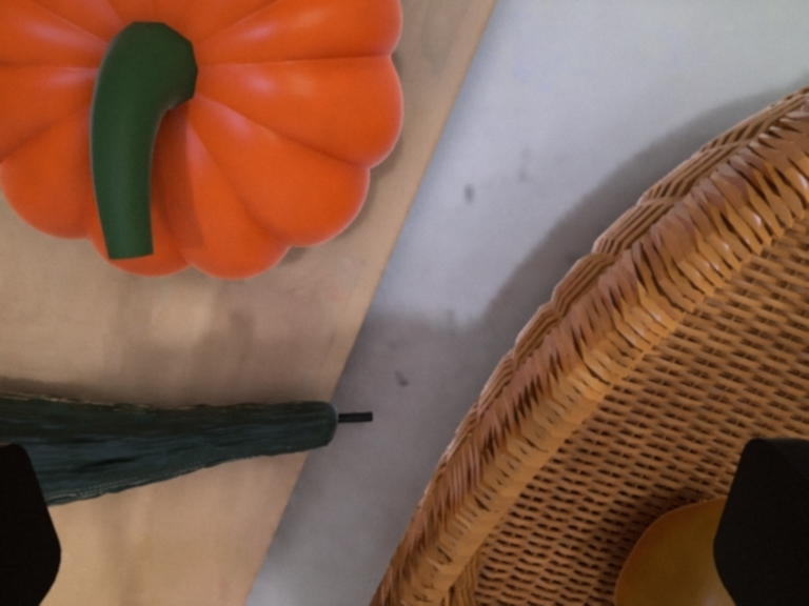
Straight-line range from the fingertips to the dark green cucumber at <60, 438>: 4.3 in.
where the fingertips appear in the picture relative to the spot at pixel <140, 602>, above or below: Above.
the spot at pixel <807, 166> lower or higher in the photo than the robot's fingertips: Higher.
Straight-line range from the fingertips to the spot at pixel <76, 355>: 5.0 in.
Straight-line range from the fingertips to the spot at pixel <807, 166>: 3.3 in.
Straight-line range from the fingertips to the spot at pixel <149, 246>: 1.8 in.
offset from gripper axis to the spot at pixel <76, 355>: 3.8 in left, 1.2 in down.
